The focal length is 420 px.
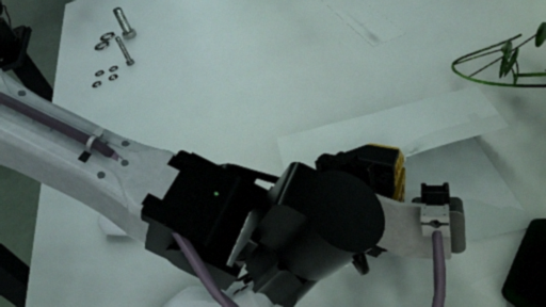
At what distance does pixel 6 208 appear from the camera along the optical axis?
180.8 cm

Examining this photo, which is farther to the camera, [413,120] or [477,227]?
[413,120]

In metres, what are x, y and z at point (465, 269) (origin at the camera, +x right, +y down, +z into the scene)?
(0.192, 0.115, 0.417)

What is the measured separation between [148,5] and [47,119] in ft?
2.879

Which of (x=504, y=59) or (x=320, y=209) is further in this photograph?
(x=504, y=59)

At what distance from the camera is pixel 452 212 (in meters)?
0.332

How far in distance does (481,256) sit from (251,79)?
0.466 metres

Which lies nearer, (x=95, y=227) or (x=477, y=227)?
(x=477, y=227)

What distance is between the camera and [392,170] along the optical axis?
37.8 centimetres

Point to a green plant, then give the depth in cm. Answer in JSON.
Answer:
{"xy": [507, 50], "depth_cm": 54.6}

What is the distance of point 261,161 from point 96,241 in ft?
0.795

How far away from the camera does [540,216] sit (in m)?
0.439

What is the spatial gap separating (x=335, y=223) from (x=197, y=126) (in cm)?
45.8

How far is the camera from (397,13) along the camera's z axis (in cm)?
79.0

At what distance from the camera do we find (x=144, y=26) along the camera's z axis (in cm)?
100.0

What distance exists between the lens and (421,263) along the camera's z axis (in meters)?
0.431

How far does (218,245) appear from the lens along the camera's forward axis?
0.992 feet

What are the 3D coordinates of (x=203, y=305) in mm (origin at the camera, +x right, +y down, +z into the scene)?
(-69, 150, 415)
